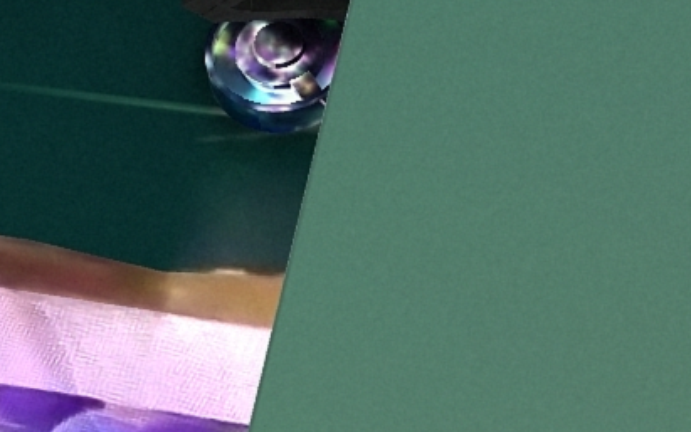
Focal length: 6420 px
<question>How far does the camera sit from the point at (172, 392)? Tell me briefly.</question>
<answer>It's roughly 2.70 m from the lens.</answer>
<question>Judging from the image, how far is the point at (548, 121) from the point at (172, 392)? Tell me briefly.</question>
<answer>It comes to 0.92 m.</answer>
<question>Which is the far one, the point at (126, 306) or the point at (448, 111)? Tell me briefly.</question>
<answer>That would be the point at (126, 306).</answer>
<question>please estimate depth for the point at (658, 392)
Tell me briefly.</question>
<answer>1.74 m.</answer>
